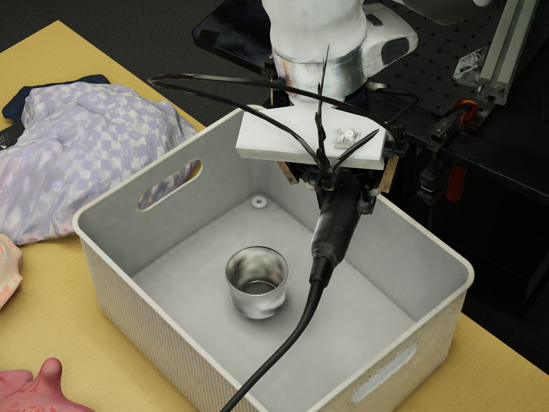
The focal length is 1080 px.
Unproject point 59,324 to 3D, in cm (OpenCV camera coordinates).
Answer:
(-26.8, 14.8, 134.0)

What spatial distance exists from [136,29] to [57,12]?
0.771 feet

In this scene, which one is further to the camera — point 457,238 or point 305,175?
point 457,238

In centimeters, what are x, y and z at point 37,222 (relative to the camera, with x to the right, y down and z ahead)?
(-31.1, 2.1, 141.1)

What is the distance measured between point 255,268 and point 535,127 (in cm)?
41.6

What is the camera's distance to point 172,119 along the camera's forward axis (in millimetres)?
1488

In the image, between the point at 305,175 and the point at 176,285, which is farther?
the point at 176,285

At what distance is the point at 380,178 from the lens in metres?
1.068

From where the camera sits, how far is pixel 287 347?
1.014 meters

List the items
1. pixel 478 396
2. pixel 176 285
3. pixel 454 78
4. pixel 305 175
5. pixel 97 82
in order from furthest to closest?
1. pixel 97 82
2. pixel 454 78
3. pixel 176 285
4. pixel 478 396
5. pixel 305 175

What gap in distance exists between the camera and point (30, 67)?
166.1 cm

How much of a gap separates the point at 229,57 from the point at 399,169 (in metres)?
0.304

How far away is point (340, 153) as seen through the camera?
36.65 inches

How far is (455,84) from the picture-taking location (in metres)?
1.458

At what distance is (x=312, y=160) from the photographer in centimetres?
94.8

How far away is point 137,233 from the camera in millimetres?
1340

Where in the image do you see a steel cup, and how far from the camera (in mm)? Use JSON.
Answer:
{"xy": [244, 270], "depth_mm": 1336}

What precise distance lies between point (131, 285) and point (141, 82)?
536 millimetres
